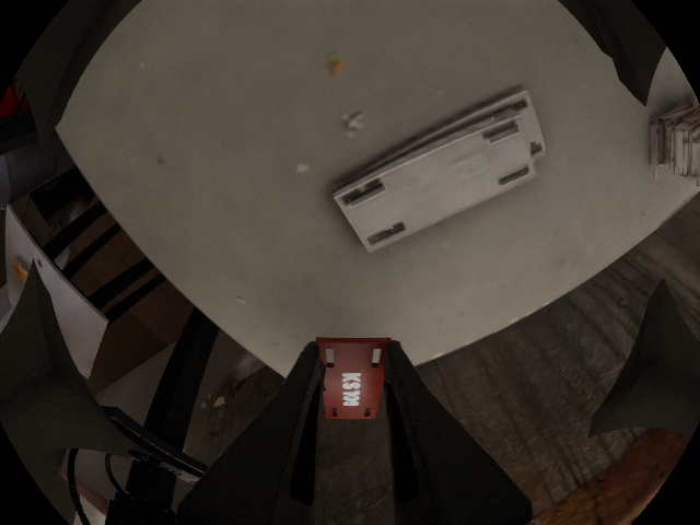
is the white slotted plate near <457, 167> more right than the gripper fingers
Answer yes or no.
Yes
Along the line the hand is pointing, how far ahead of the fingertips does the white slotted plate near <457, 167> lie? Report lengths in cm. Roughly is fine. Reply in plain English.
Still 2 cm.
